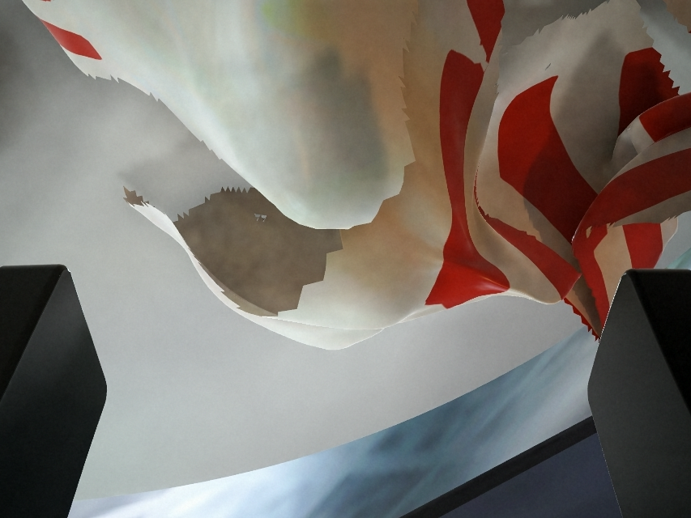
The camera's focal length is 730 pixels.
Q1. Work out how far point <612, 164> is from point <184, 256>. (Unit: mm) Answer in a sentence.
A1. The distance is about 223 millimeters.

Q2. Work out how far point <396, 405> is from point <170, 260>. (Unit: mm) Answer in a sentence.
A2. The distance is about 229 millimeters.

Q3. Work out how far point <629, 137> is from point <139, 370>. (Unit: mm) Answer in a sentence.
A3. The distance is about 281 millimeters.

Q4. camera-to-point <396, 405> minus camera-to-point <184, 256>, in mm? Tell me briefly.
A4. 162 millimeters farther.

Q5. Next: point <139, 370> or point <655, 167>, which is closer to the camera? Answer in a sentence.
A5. It's point <655, 167>.

